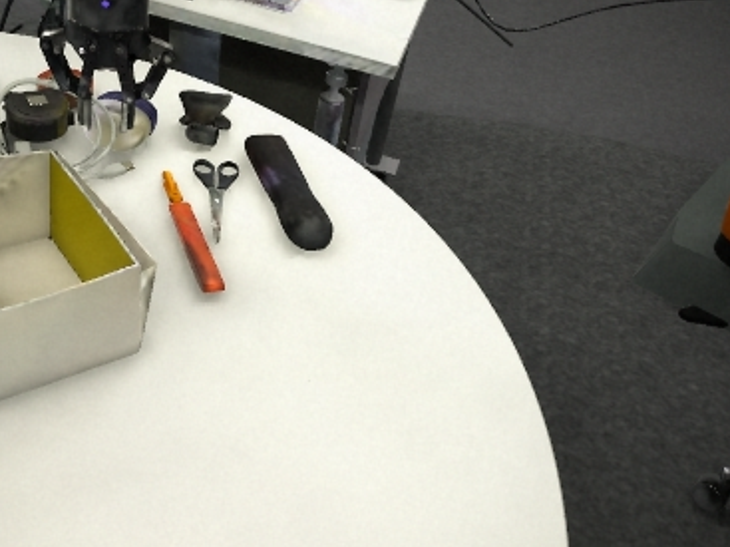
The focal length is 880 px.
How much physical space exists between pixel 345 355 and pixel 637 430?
1174mm

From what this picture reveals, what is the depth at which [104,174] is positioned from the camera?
90.6 centimetres

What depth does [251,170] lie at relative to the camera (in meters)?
0.977

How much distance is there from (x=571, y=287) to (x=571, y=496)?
0.613m

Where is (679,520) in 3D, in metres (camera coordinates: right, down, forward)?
(0.562, 0.442, 1.639)

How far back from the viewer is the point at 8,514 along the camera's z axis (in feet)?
1.956

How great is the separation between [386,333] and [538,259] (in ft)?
4.643

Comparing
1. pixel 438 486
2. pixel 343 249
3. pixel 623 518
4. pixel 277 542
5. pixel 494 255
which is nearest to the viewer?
pixel 277 542

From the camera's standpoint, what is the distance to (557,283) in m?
2.112

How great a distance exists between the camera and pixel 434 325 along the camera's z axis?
2.749 feet

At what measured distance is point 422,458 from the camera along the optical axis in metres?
0.712

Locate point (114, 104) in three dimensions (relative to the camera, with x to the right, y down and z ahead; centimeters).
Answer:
(-27.5, -18.6, 94.1)

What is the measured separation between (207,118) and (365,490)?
50.5 centimetres

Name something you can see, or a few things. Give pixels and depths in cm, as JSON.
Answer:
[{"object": "black clip", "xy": [205, 110], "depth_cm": 99.4}, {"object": "tape measure", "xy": [52, 122], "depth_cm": 92.3}, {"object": "white open box", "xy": [72, 311], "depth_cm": 65.2}]

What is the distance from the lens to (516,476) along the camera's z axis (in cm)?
71.8

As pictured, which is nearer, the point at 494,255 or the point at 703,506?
the point at 703,506

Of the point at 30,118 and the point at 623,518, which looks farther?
the point at 623,518

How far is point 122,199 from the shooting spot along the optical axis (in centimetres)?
89.0
